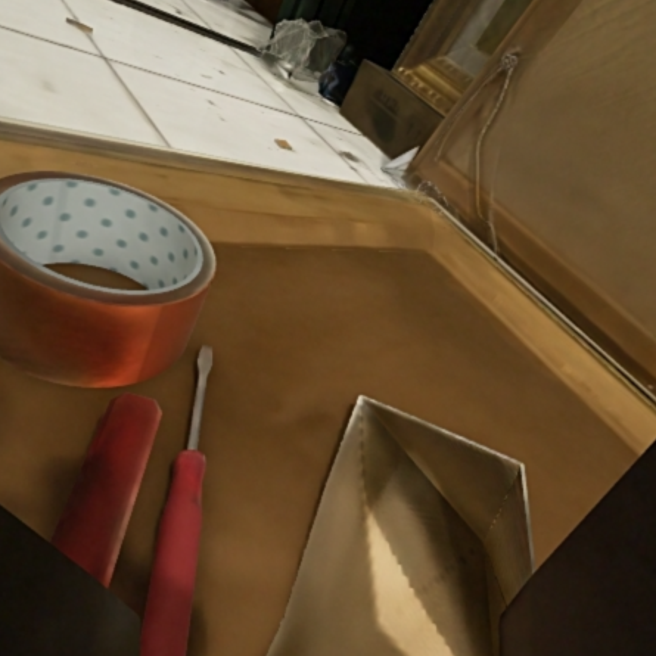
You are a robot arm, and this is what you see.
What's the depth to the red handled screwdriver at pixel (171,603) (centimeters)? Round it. 16 centimeters.
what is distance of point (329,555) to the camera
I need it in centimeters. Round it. 21 centimeters.
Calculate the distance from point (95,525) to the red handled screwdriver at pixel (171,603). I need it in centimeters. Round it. 4 centimeters.
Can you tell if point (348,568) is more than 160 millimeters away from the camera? Yes.
